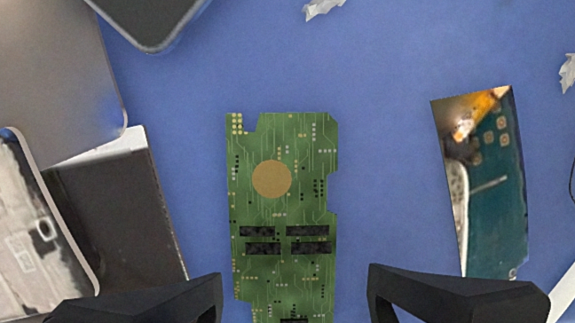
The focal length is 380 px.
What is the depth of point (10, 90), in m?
0.130
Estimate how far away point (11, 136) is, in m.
0.123
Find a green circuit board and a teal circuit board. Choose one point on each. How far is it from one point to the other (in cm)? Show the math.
Green circuit board: at (272, 190), depth ≈ 14.2 cm
Teal circuit board: at (499, 183), depth ≈ 14.3 cm
Gap across the image ≈ 9.6 cm
Depth gap = 14.3 − 14.2 = 0.1 cm
Straight-line distance = √(gap across the image² + depth gap²) = √(9.6² + 0.1²) = 9.6 cm
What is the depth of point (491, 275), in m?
0.146
